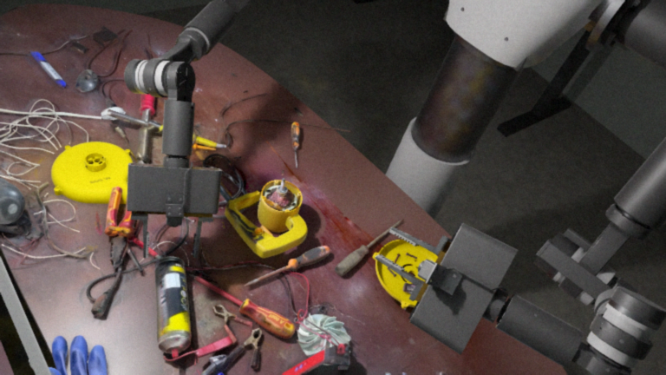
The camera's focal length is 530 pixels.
What distance separates the yellow fan cover at pixel (92, 188) from the camera? Roughly is fine.
=> 40 in
What distance separates the black yellow spray can at pixel (170, 332) from the camera? Roughly is fine.
=> 33 in
What distance separates the grey handled screwdriver at pixel (342, 270) from the camera? Roughly is fine.
=> 41 in
What distance separates the blue glove at pixel (96, 365) from the camera? Roughly is fine.
=> 32 in
What distance separates the surface at (506, 355) from the camera? Roughly is fine.
=> 41 in
What distance separates the surface at (33, 46) from the camera? Roughly is fine.
=> 51 in
